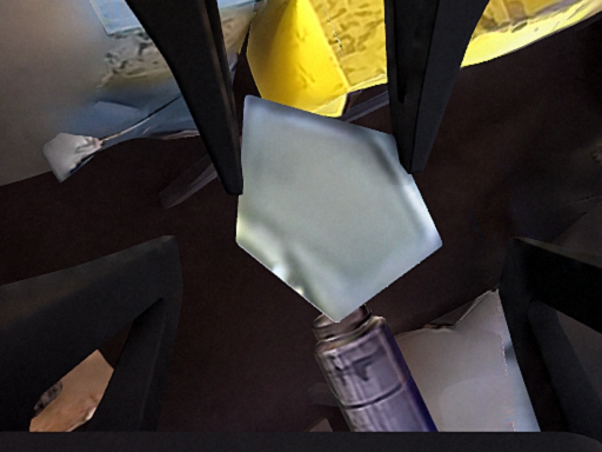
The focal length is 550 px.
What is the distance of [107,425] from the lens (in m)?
0.09

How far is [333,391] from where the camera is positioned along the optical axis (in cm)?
27.1

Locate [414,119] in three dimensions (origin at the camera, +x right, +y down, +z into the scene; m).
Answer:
(0.023, -0.021, 0.110)

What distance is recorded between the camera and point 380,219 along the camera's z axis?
0.12 meters

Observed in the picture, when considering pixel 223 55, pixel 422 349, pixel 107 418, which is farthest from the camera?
pixel 422 349

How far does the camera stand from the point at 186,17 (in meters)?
0.09

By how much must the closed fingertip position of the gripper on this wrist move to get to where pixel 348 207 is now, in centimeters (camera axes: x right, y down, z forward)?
(0.2, -1.2, 0.7)

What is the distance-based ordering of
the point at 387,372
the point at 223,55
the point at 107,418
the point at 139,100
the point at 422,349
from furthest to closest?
the point at 422,349
the point at 139,100
the point at 387,372
the point at 223,55
the point at 107,418

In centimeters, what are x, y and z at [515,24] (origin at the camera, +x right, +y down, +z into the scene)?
(32.3, -30.3, 82.3)

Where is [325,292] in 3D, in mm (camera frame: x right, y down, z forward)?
(5, 14, 119)

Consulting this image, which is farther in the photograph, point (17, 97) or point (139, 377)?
point (17, 97)

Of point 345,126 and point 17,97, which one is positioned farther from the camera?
point 17,97

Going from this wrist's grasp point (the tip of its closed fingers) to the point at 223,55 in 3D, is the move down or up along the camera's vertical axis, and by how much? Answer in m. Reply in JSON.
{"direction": "up", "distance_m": 0.045}

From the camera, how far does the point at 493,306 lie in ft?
3.94

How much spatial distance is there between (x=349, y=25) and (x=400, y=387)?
515 millimetres

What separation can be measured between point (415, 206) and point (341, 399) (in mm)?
168

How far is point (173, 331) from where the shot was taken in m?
0.11

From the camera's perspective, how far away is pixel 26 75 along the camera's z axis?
50.8cm

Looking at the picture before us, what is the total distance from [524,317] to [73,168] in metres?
0.61

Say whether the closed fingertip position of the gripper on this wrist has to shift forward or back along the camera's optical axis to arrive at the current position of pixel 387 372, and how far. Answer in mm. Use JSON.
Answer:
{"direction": "forward", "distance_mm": 144}

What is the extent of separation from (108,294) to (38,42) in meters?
0.49

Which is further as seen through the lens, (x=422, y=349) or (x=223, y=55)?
(x=422, y=349)

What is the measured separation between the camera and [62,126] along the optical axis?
0.58 meters

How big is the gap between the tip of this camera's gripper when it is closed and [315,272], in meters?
0.006

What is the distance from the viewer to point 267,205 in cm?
12.5
